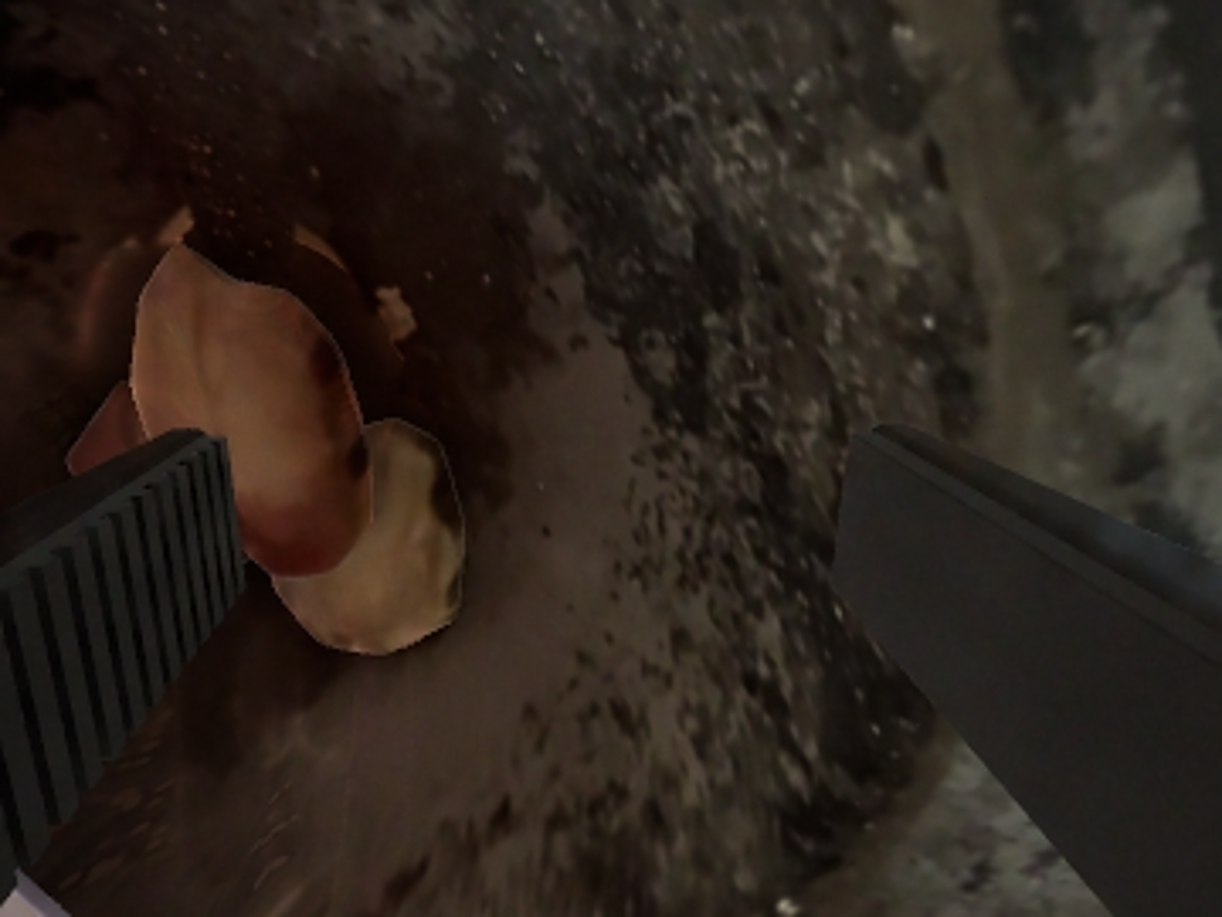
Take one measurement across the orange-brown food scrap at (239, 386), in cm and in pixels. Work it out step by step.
Real size ≈ 12.5 cm
Endpoints: (149, 280), (366, 535)
Size in the image = √((366 − 149)² + (535 − 280)²) = 335 px
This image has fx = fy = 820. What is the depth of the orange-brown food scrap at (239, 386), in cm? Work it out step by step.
Depth = focal length × real size / size in the image = 820 × 12.5 / 335 = 30.6 cm
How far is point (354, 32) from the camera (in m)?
0.260
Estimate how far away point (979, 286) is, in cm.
15.9
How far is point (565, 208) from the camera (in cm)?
26.7
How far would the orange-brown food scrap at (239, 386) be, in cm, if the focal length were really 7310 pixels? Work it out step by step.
Depth = focal length × real size / size in the image = 7310 × 12.5 / 335 = 272.8 cm
